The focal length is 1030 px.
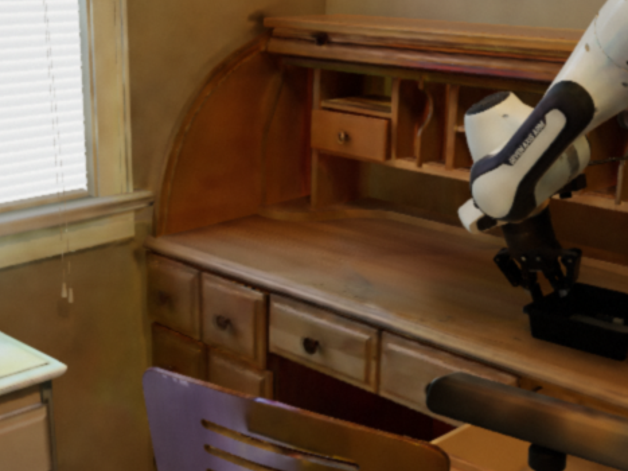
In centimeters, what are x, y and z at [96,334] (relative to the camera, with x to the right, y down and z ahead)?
(-45.6, 20.7, 213.4)

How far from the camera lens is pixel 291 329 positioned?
1.832m

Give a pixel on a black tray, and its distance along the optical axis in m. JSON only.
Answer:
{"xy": [581, 334], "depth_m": 1.507}

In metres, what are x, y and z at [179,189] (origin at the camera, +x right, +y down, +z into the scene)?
(-0.276, -0.095, 2.096)

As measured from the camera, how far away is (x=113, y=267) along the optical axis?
213.2cm

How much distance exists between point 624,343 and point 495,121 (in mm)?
363

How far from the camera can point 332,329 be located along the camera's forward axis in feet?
5.766

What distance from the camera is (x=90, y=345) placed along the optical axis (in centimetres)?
212.9

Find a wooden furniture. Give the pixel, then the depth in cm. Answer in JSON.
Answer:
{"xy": [178, 291], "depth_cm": 203.8}

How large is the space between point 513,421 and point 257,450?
584 millimetres

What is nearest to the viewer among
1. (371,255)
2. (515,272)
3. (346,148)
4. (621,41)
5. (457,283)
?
(621,41)

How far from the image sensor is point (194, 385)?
125.2 cm

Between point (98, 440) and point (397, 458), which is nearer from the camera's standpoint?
point (397, 458)

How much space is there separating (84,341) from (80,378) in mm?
82

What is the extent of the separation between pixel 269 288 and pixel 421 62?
19.98 inches

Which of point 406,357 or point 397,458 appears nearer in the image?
point 397,458

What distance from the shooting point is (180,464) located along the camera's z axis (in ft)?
4.403

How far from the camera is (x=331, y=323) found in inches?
69.41

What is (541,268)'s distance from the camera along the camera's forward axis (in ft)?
5.120
